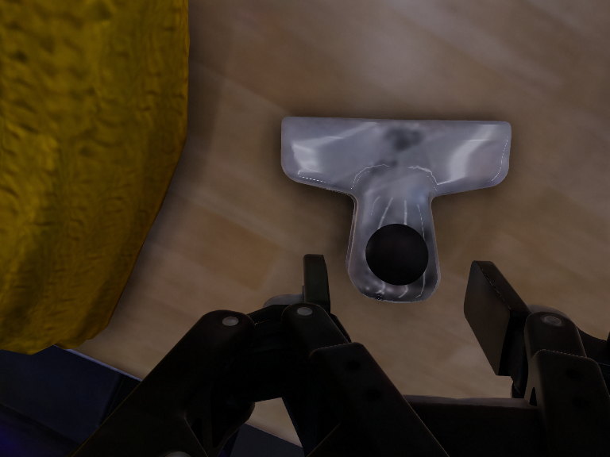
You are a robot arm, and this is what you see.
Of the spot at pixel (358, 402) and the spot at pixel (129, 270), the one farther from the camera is the spot at pixel (129, 270).
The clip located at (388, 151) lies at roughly 18 cm from the camera.
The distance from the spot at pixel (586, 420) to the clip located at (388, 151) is 12 cm.
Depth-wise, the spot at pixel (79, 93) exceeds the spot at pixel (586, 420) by 7 cm.
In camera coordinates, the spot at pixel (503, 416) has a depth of 9 cm.
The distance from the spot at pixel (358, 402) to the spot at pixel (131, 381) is 33 cm.
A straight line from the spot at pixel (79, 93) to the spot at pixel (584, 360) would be 15 cm long.
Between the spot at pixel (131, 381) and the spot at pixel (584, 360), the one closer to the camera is the spot at pixel (584, 360).
